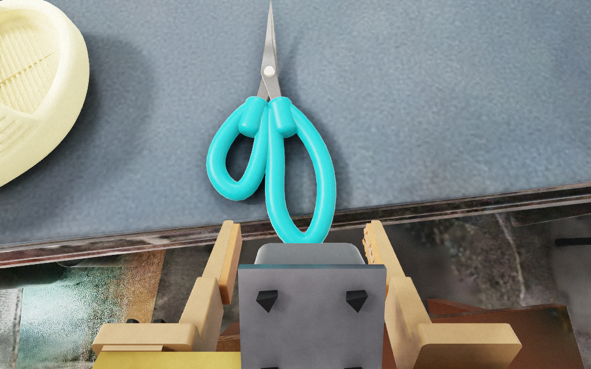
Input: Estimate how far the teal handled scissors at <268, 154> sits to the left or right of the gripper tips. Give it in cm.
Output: From here, 2 cm left.
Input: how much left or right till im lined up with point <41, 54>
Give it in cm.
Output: Probably 16 cm left.
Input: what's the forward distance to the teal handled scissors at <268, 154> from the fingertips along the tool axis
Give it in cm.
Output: The teal handled scissors at <268, 154>: 6 cm.
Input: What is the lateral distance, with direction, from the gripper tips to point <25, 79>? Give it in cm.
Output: It comes to 17 cm left.
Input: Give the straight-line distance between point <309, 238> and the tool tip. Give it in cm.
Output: Distance is 3 cm.
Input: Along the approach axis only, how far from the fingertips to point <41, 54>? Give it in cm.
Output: I'd say 10 cm.
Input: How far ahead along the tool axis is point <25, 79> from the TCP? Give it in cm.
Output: 8 cm along the approach axis.
